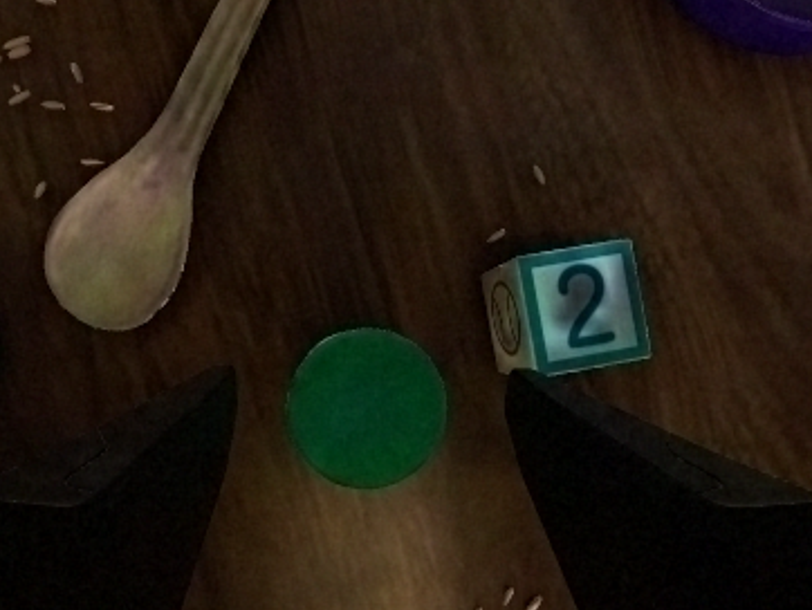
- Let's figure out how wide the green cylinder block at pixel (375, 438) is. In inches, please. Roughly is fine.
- Side to side, the width of the green cylinder block at pixel (375, 438) is about 1 inch.
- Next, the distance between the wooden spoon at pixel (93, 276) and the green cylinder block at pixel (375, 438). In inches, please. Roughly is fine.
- From the wooden spoon at pixel (93, 276) to the green cylinder block at pixel (375, 438) it is 4 inches.
